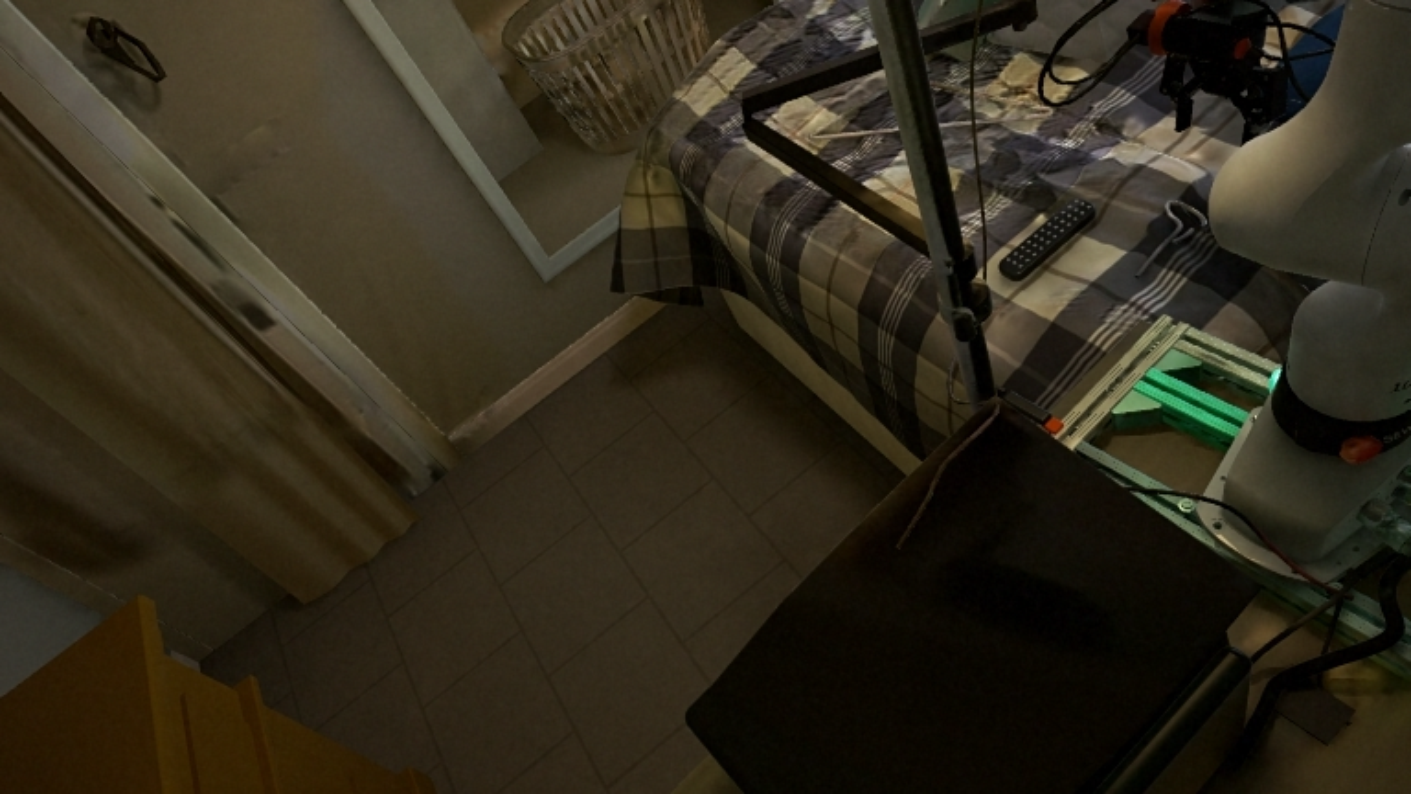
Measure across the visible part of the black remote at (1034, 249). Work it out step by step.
Real size ≈ 17.4 cm
Endpoints: (1003, 277), (1090, 202)
Size in the image = √((1090 − 1003)² + (277 − 202)²) = 115 px
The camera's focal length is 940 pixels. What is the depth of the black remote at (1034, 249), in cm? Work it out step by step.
Depth = focal length × real size ÷ size in the image = 940 × 17.4 ÷ 115 = 142.2 cm
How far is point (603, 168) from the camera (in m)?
2.709
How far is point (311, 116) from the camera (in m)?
2.049
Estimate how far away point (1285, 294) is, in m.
1.252
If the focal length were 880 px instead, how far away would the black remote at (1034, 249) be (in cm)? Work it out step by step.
Depth = focal length × real size ÷ size in the image = 880 × 17.4 ÷ 115 = 133.1 cm
